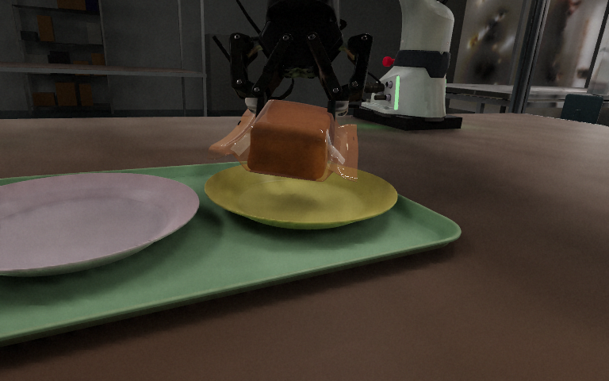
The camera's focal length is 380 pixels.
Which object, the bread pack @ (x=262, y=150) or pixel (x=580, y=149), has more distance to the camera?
Farther: pixel (x=580, y=149)
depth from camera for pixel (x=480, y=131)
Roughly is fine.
Its depth is about 91 cm.
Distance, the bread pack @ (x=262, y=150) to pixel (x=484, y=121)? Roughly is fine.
Approximately 96 cm.
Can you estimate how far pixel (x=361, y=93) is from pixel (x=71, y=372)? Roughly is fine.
About 30 cm apart.
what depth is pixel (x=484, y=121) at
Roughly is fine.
Roughly 109 cm from the viewpoint.
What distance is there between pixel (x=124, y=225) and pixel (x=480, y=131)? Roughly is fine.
The distance is about 85 cm.
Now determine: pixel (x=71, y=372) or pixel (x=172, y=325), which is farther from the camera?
Probably pixel (x=172, y=325).
